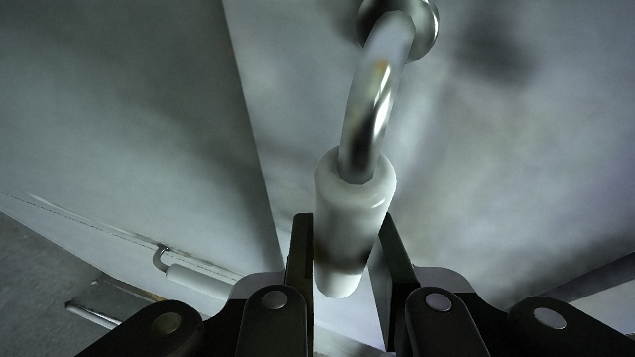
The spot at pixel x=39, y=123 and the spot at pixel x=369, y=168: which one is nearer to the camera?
The spot at pixel x=369, y=168.

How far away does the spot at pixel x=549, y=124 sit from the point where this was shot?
Approximately 2.8 inches.

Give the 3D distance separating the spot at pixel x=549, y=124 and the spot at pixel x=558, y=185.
Approximately 0.9 inches.

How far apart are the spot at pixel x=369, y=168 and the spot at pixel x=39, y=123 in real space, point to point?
Approximately 9.5 inches.

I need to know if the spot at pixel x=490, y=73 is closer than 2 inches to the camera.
No.

